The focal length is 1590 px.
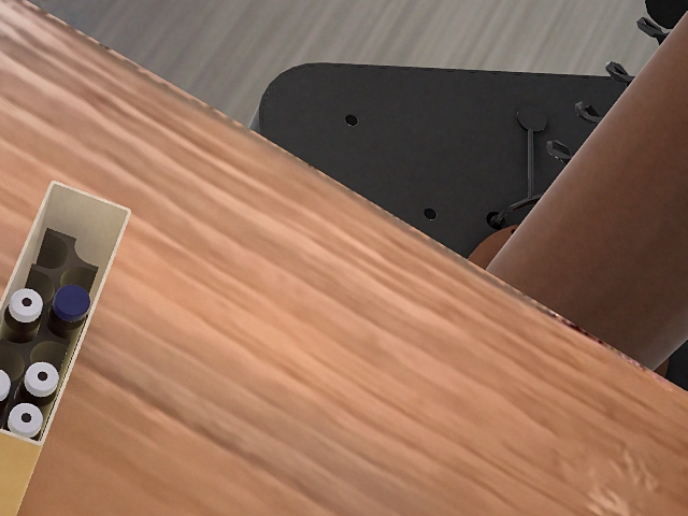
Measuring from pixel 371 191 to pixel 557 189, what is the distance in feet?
0.69

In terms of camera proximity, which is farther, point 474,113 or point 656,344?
point 474,113

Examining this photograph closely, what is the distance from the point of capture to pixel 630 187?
106.9cm

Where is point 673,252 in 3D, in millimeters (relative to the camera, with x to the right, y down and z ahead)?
(223, -4, 1075)

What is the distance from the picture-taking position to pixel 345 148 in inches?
52.95

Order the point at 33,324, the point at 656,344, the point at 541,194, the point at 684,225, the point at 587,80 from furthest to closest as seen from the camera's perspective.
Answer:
the point at 587,80, the point at 541,194, the point at 656,344, the point at 684,225, the point at 33,324

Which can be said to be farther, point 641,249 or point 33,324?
point 641,249

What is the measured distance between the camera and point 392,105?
138.4 centimetres

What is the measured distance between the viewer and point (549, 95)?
144.7 centimetres

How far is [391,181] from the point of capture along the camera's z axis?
134.3cm

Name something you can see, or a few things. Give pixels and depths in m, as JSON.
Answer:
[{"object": "white topped vial", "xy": [18, 324], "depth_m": 0.554}]

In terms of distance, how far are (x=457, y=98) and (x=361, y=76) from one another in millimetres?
90

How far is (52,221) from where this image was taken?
596 millimetres

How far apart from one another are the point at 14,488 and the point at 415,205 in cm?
81.0

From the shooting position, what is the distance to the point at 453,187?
53.54 inches

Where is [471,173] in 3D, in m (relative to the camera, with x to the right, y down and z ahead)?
(0.110, -0.073, 1.374)

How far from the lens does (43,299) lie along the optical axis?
592 mm

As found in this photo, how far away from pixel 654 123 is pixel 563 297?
18.5 centimetres
